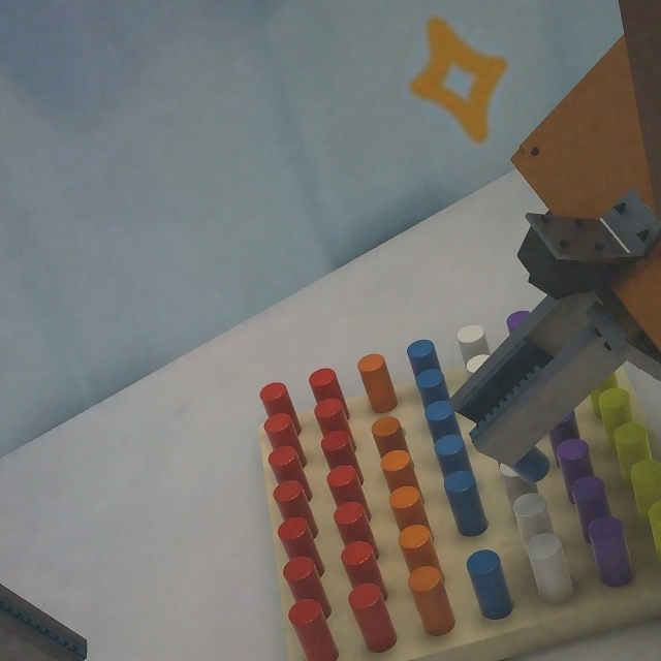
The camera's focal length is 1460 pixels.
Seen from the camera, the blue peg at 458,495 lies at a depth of 0.66 meters.
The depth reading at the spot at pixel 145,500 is 0.78 meters.
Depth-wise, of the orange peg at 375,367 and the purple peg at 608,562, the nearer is the purple peg.
